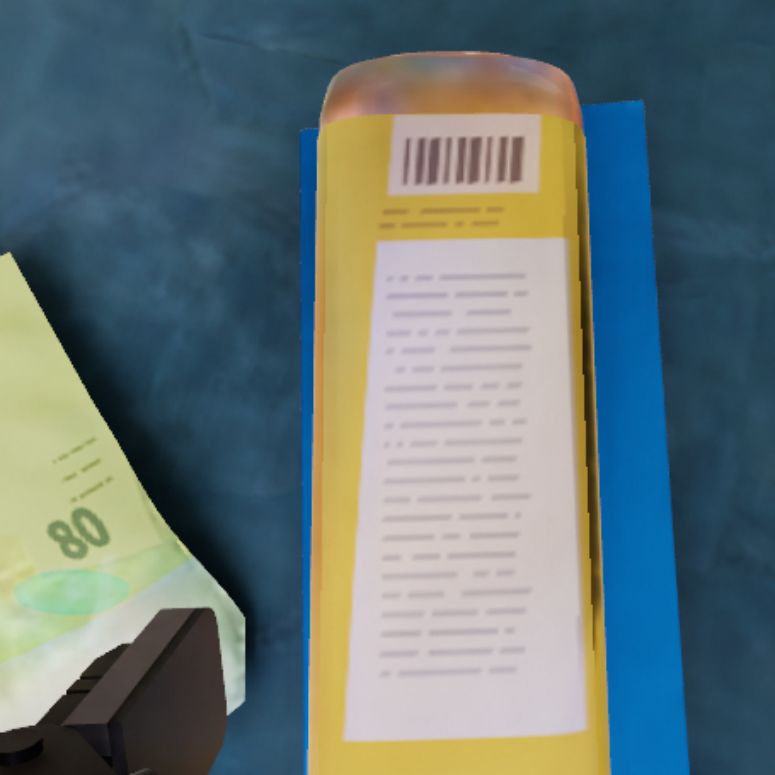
**Question:** alignment move for point (389, 138)? Answer in inches. Roughly is fine. Answer in a sentence.
**Answer:** Lining the jaws up with point (389, 138) requires a translation of 1 in left and 3 in up.

**Question:** Tell me how much farther the gripper must advance to line up with point (539, 588). Answer in inches. Roughly is fine. Answer in a sentence.
**Answer:** Moving straight along its axis, the tool tip reaches the level of point (539, 588) after 1 in.

**Question:** Can you tell how far point (496, 426) is from the camera? Answer in inches. Roughly is fine. Answer in a sentence.
**Answer:** Looking through the camera, point (496, 426) is about 7 in away.

